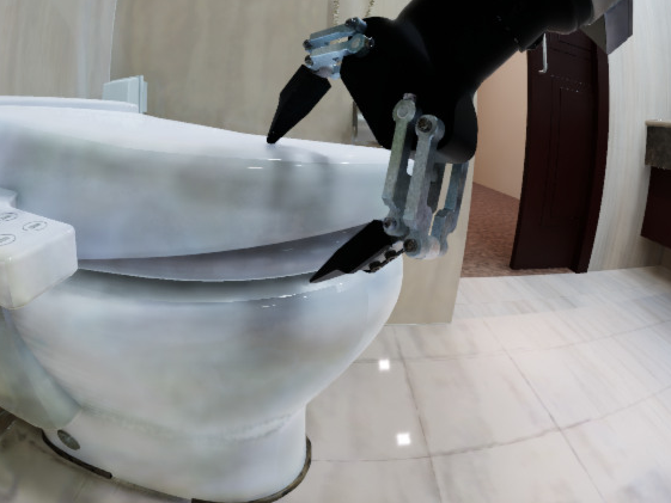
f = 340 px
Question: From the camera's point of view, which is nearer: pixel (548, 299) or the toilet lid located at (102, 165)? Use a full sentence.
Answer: Between pixel (548, 299) and the toilet lid located at (102, 165), the lens is nearest to the toilet lid located at (102, 165).

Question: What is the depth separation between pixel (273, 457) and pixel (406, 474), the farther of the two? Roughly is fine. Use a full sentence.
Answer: Along the optical axis, pixel (406, 474) is offset behind pixel (273, 457) by 9 cm.

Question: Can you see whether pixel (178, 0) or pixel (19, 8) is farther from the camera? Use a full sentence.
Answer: Of pixel (178, 0) and pixel (19, 8), the more distant from the viewpoint is pixel (178, 0).

